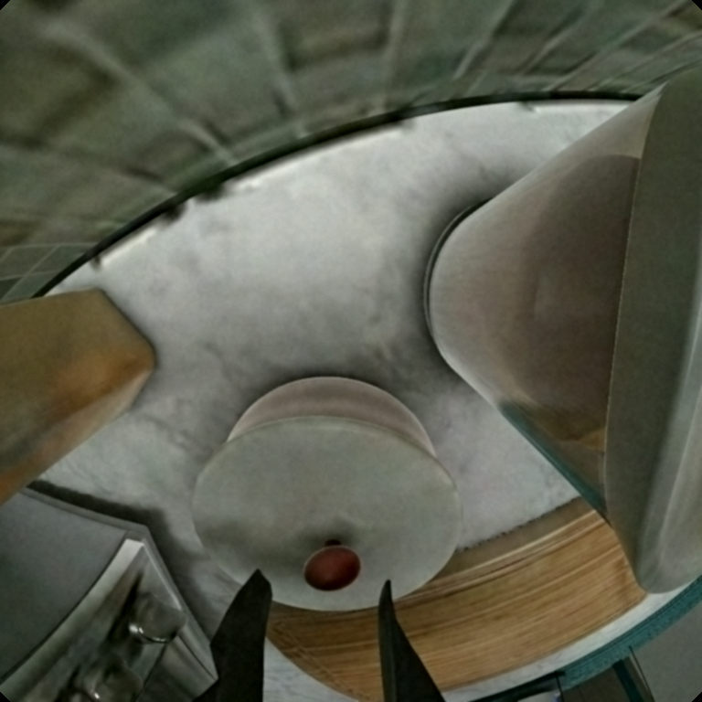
The axial distance from the jaws to the white lid at <332, 531> is two centimetres.
Projected onto the approach axis, the distance from the fingertips to the point at <163, 403> comes to eight centimetres.
I need to move sideways to line up with the point at <446, 138>, and the move is six centimetres right.
Compared with the fingertips, the point at <163, 403> sits off to the side by ten centimetres left.
To be level with the point at <446, 138>, the gripper must still advance eight centimetres.
The point at <176, 620> lies to the gripper's left.
The camera depth at the point at <176, 620> is fourteen centimetres.
